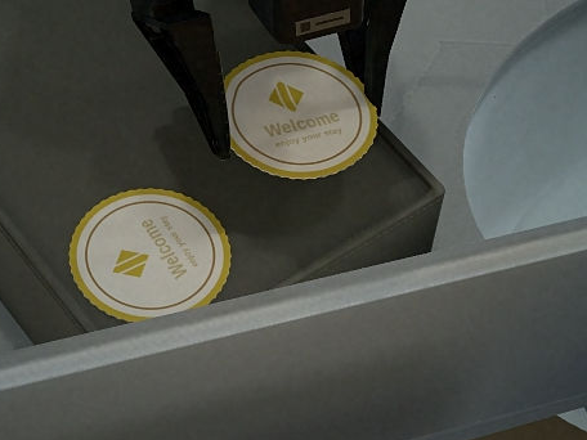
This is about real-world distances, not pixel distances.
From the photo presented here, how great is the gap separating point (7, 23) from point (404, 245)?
0.804 feet

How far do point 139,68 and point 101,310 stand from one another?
15.2cm

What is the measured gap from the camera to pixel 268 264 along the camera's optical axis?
0.82 metres

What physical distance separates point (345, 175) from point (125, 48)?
0.14 meters

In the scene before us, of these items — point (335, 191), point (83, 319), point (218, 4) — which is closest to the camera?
point (83, 319)

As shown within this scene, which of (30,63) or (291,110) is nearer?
(291,110)

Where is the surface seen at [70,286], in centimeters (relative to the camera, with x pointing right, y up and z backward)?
(-10.8, -3.2, -80.8)

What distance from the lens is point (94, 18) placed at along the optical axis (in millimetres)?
906

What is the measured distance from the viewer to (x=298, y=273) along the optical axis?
81.8 cm

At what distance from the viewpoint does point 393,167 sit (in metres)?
0.87

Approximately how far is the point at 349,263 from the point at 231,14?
0.17m

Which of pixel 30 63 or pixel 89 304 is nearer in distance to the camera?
pixel 89 304

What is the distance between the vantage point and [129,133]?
864mm

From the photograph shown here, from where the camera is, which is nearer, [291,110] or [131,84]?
[291,110]

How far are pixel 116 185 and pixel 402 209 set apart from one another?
0.476 ft

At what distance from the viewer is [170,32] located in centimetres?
75.5

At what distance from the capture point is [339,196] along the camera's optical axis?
0.85 meters

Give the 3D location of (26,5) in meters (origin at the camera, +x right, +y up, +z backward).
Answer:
(-0.145, 0.117, -0.907)

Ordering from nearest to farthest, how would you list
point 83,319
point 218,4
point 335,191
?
point 83,319
point 335,191
point 218,4

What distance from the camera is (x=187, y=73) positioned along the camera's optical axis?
78.1cm

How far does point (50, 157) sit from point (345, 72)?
0.16m

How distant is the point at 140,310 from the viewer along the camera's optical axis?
80.2 centimetres

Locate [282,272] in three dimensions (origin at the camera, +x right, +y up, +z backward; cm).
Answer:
(-0.5, -2.6, -82.4)
